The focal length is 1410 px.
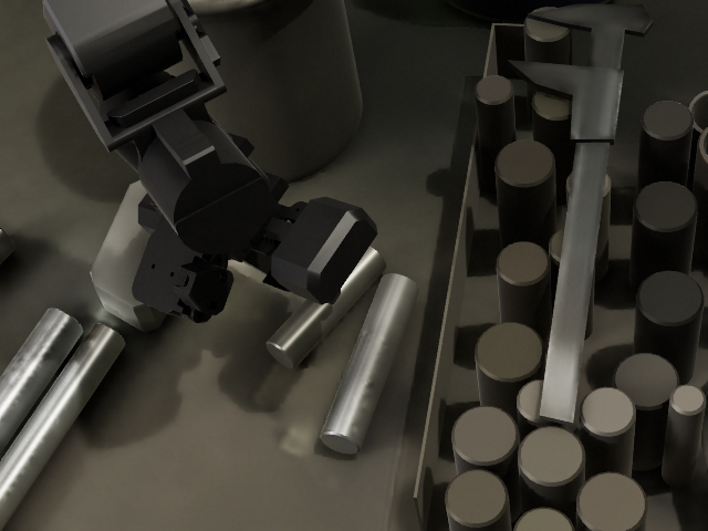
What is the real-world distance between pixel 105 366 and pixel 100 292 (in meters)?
0.056

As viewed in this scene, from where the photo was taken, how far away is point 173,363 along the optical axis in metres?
1.001

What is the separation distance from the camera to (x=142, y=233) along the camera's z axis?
3.368 feet

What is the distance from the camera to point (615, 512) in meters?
0.791

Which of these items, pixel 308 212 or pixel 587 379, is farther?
pixel 587 379

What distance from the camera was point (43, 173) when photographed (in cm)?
111.6

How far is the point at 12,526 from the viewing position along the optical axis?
0.945m

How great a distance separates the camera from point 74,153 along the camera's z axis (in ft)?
3.688

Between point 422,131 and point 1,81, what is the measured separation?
36.1 cm

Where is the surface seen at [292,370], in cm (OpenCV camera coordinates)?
(-4.3, 7.3, 98.6)

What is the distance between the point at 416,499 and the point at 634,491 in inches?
5.31

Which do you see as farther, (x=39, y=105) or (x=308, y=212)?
(x=39, y=105)

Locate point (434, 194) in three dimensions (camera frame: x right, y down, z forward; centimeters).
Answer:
(6.0, -5.3, 105.6)

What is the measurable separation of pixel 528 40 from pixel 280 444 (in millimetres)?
333

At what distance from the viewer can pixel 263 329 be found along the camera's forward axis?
1.008m

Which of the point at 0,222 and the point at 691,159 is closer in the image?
the point at 691,159

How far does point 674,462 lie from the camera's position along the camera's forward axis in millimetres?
871
